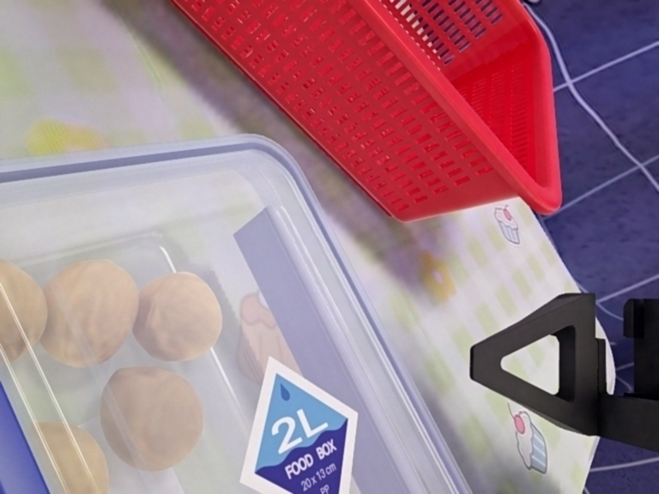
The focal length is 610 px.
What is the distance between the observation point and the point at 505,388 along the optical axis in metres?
0.27

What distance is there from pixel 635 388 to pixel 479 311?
0.17 meters

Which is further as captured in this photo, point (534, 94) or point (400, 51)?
point (534, 94)

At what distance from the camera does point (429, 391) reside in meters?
0.38

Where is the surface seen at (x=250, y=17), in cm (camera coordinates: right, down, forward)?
(-4.4, -12.8, 33.8)

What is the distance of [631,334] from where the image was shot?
292mm

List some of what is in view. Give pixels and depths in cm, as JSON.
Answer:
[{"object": "red plastic basket", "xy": [468, 112], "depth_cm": 32.2}]

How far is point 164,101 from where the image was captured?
0.32 meters

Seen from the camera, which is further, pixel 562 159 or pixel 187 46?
pixel 562 159

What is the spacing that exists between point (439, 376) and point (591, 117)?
1.104 feet

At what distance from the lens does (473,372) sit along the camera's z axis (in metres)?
0.26

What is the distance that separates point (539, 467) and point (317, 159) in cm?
26.6

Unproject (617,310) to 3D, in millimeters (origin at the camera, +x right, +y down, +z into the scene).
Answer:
(301, 66, 634)

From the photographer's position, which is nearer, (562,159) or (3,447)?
(3,447)

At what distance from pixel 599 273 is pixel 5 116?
0.57 metres

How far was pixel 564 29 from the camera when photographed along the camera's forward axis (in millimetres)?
600

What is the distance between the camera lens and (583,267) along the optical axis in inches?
25.14

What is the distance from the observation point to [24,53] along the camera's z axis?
271 millimetres
